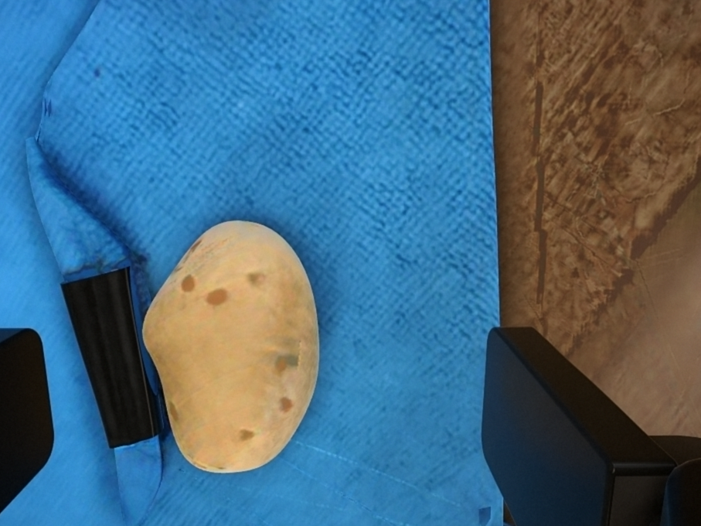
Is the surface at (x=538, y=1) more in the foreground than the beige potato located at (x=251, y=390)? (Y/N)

N.

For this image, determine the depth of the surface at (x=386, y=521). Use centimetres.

About 15.9 cm.

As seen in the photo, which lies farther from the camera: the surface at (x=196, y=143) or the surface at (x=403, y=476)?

The surface at (x=403, y=476).

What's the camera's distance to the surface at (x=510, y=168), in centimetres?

About 14.4 cm.

